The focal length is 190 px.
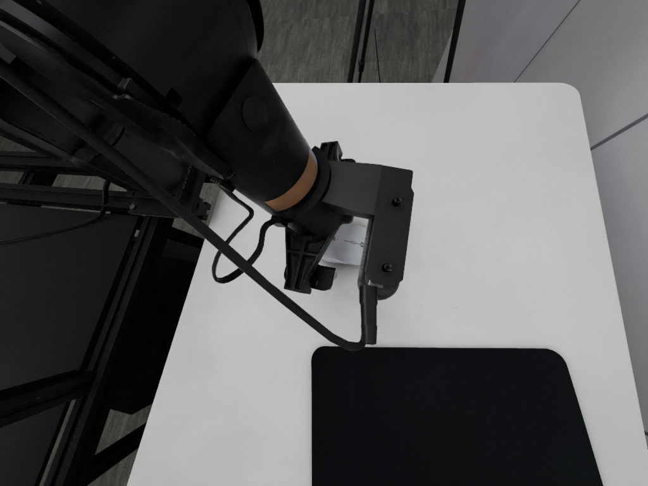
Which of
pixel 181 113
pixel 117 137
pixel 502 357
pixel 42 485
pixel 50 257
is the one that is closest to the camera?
pixel 181 113

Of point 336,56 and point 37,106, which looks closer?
point 37,106

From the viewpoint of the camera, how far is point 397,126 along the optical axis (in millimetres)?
353

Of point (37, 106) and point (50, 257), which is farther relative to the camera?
point (50, 257)

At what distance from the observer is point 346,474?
9.19 inches

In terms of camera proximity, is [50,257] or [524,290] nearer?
[524,290]

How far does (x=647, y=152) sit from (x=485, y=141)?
0.18 metres

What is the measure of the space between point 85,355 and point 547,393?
0.63m

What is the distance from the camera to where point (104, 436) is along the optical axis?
97.3 centimetres

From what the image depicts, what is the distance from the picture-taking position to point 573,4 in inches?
16.91

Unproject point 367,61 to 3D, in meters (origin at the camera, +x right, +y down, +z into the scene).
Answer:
(0.314, -1.319, 1.403)

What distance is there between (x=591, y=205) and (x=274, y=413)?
0.54 m

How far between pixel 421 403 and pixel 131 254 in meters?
0.50

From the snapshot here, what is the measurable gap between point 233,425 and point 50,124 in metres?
0.39

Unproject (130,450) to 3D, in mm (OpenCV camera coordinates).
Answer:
(-468, 501, 466)

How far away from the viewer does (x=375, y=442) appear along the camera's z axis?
0.781 feet

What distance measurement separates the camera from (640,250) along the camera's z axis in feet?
0.84

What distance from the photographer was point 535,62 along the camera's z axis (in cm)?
51.2

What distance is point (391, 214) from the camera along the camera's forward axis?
0.13 meters

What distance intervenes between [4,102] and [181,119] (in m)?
0.24

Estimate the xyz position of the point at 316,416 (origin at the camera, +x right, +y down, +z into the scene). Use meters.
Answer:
(-0.010, 0.226, 0.252)

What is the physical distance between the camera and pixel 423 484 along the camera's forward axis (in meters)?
0.22

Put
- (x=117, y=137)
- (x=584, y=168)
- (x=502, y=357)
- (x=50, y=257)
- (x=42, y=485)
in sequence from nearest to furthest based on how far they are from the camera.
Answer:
(x=117, y=137)
(x=502, y=357)
(x=584, y=168)
(x=50, y=257)
(x=42, y=485)
